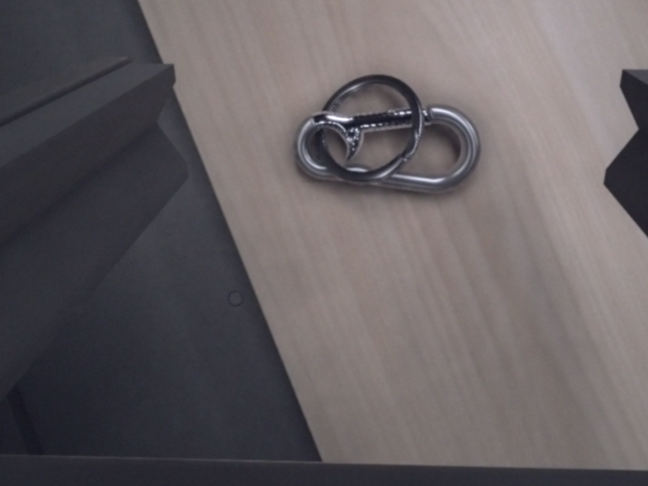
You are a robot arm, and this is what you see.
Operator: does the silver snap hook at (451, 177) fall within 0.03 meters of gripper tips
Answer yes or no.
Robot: no
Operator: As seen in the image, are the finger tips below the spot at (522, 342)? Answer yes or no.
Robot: no
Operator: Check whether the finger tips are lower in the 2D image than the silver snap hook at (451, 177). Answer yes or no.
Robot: no
